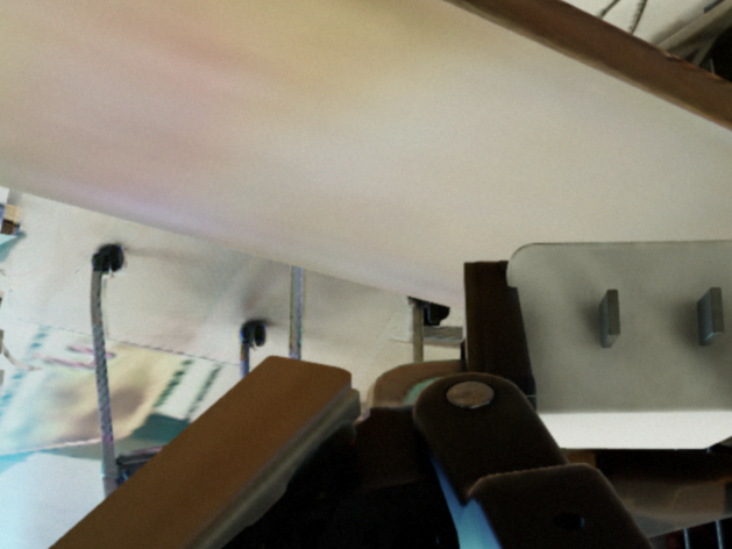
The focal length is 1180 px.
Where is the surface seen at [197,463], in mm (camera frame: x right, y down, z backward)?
(-15, 17, -105)

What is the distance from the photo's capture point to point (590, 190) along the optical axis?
0.34 metres

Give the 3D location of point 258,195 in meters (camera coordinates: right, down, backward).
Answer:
(-0.031, -0.023, -0.348)

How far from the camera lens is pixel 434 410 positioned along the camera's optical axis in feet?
0.40

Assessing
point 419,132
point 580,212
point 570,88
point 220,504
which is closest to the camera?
point 220,504

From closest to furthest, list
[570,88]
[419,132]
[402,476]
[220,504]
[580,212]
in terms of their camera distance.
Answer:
[220,504] < [402,476] < [570,88] < [419,132] < [580,212]

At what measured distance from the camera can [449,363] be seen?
0.14 metres

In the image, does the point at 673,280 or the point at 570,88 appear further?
the point at 570,88

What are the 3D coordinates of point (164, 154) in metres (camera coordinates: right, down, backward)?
(-0.055, -0.033, -0.324)

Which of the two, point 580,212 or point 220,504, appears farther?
point 580,212

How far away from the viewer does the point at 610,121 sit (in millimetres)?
306

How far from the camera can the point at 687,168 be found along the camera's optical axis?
1.084ft

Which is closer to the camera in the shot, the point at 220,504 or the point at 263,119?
the point at 220,504

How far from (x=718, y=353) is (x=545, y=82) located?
148mm

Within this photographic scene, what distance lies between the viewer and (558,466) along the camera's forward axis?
0.10 meters

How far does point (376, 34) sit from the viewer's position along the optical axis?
0.27 m

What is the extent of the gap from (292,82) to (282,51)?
0.01 meters

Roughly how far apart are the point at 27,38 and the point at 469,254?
166mm

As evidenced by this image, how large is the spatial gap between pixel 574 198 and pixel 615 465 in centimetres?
174.4

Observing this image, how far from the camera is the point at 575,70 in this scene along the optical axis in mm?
284

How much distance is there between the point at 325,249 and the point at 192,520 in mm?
287

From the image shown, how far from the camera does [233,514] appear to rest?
102 millimetres

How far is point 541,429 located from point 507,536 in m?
0.02
